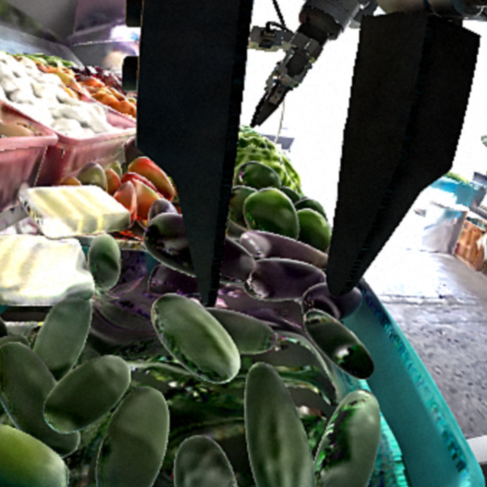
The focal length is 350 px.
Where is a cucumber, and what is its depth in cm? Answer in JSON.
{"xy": [188, 334], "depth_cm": 15.5}
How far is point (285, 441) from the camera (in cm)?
13.3
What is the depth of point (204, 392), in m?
0.195
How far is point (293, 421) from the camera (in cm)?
14.2
